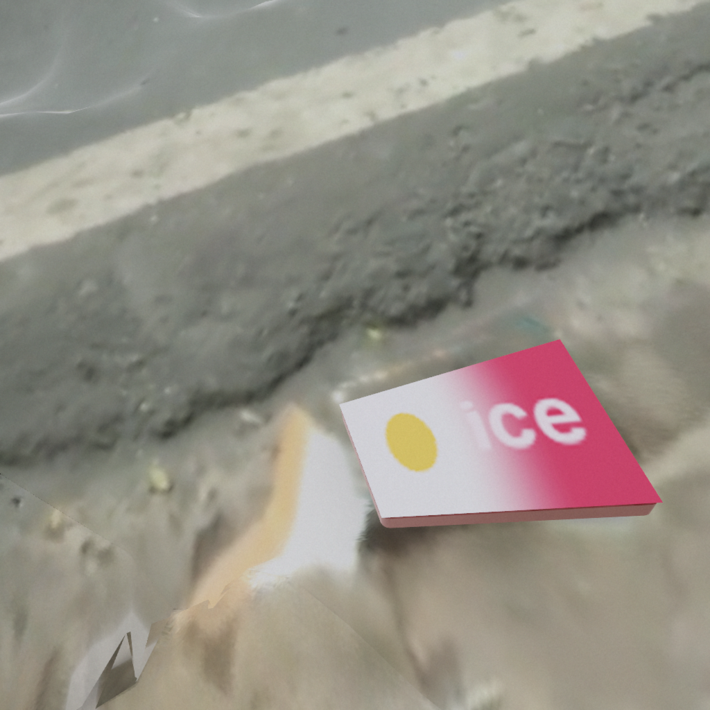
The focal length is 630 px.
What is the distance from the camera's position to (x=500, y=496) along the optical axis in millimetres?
320

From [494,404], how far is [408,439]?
5.6cm

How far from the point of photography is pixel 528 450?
0.338 m

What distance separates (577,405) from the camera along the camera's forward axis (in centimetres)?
35.2

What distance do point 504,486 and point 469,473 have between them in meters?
0.021

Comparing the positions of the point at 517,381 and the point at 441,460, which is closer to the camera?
the point at 441,460

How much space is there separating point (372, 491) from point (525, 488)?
8.1 centimetres

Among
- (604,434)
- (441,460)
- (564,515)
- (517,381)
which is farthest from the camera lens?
(517,381)

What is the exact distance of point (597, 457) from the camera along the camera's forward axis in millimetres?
320

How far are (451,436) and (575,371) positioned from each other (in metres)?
0.084

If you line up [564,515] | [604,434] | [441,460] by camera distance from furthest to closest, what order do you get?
[441,460] → [604,434] → [564,515]

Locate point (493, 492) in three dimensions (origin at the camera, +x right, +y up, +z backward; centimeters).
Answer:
(7.1, -7.0, -32.3)

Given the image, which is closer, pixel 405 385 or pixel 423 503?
pixel 423 503

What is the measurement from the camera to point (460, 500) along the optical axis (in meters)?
0.326

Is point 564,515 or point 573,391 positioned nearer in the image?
point 564,515

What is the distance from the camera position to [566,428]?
1.121 feet

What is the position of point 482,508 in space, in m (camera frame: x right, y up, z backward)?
(0.064, -0.077, -0.318)

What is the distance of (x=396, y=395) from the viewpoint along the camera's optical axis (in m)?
0.395

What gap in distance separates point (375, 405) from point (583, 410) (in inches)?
4.77

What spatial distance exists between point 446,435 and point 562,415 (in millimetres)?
65

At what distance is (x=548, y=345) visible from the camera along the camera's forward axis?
1.312 feet

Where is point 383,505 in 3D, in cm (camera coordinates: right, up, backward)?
(1.5, -8.0, -33.8)

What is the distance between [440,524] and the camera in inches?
13.10
